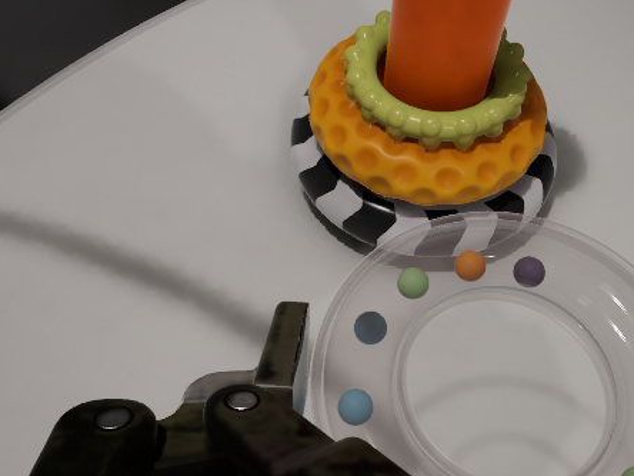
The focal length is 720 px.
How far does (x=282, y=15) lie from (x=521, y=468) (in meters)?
0.24

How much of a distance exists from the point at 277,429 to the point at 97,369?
157 mm

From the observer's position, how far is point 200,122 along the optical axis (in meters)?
0.32

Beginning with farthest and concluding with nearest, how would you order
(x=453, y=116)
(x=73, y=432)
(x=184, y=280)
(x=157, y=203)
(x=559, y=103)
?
(x=559, y=103) > (x=157, y=203) > (x=184, y=280) > (x=453, y=116) > (x=73, y=432)

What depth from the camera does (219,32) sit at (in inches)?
13.79

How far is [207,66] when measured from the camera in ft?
1.10

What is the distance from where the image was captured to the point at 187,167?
0.30 metres

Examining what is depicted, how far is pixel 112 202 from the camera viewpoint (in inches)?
11.43

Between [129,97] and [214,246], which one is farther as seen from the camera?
[129,97]

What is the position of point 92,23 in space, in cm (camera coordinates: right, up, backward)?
(-52.8, 50.5, -170.7)

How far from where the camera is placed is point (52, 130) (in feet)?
1.03

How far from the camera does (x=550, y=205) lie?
11.19 inches

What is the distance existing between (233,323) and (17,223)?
0.10m

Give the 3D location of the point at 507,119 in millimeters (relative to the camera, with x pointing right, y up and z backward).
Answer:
(67, 42, -249)

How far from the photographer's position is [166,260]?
10.76 inches

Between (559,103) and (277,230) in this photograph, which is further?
(559,103)
